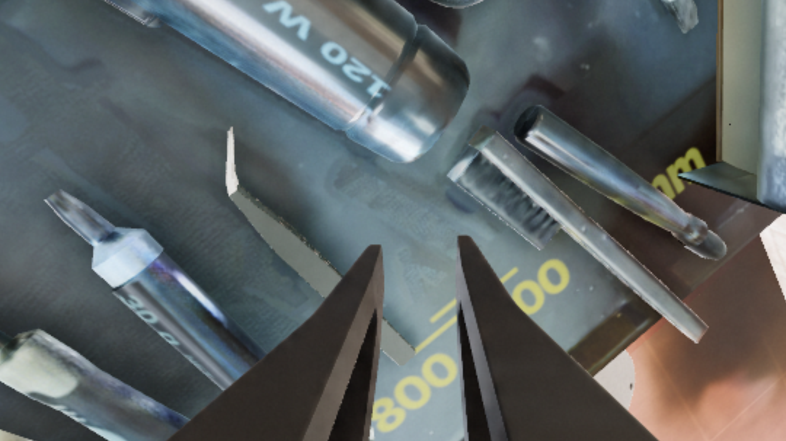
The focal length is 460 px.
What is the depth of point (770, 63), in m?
0.16
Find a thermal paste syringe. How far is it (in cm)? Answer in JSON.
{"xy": [181, 322], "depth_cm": 14.9}
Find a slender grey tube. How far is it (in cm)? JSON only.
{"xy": [539, 134], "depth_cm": 17.2}
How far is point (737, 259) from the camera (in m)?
1.33
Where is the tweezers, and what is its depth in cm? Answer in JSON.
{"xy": [304, 251], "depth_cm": 16.7}
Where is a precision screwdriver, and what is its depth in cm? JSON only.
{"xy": [32, 351], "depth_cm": 14.3}
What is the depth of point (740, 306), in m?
1.38
